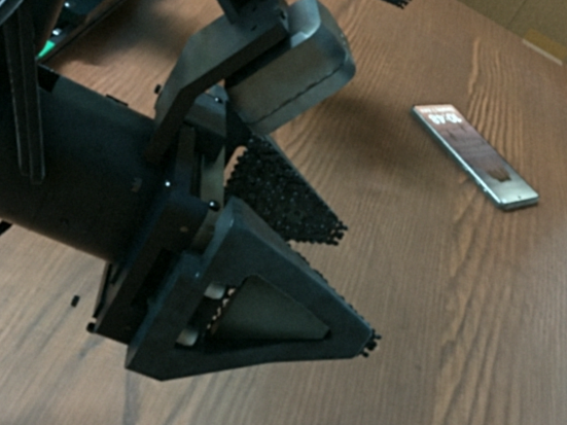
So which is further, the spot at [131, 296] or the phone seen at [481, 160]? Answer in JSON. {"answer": "phone seen at [481, 160]"}
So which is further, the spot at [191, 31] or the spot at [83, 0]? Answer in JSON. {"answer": "spot at [191, 31]"}
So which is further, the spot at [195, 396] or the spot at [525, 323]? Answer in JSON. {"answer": "spot at [525, 323]"}
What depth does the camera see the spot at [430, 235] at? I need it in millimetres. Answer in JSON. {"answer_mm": 714}
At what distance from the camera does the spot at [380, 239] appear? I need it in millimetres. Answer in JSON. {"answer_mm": 675}
